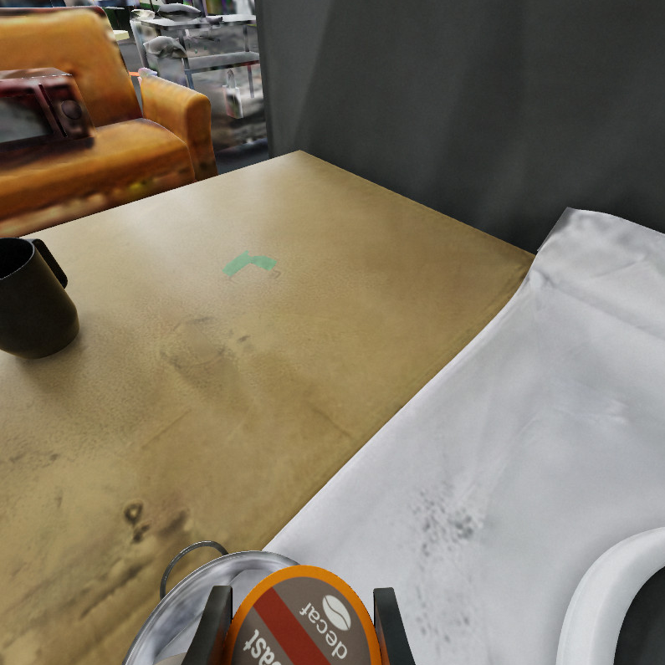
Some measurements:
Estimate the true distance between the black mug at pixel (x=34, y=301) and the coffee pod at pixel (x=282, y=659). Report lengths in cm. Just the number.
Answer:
35.9
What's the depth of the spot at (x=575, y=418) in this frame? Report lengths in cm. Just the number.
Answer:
33.2
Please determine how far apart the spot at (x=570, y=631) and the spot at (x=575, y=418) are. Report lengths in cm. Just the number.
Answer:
17.4
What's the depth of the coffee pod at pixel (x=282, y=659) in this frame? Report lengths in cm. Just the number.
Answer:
10.7
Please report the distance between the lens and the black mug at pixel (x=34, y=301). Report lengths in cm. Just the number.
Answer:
30.7
